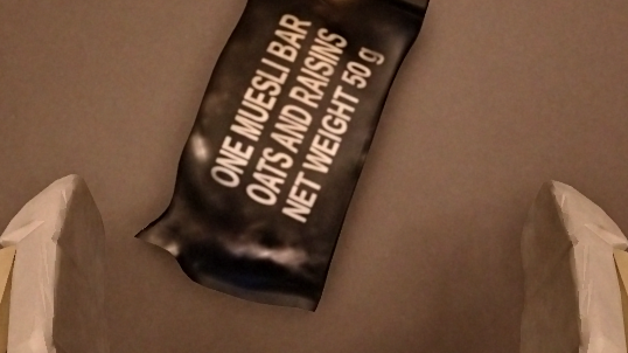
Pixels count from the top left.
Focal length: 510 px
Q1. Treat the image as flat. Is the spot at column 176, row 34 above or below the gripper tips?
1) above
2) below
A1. 1

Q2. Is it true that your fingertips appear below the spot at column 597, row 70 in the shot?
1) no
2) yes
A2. 2

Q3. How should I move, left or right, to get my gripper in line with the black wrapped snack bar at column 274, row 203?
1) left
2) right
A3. 1

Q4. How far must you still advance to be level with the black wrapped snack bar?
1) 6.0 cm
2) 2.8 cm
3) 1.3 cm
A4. 3

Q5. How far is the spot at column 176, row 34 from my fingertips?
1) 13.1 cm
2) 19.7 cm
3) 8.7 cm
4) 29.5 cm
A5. 3

